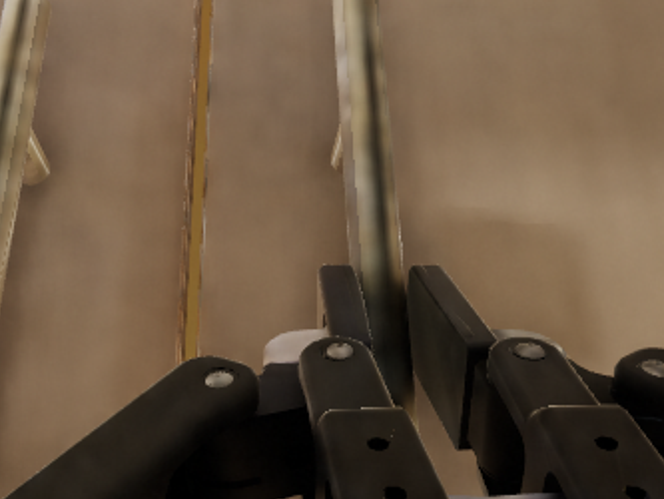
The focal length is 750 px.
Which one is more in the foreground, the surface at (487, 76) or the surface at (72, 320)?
The surface at (72, 320)

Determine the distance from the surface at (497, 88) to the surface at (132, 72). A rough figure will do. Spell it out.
Eleven centimetres

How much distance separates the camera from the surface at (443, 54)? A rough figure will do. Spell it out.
Twenty-three centimetres

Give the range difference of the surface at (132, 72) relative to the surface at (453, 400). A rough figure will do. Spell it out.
Eight centimetres

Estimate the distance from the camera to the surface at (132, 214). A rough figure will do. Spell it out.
Twenty-one centimetres

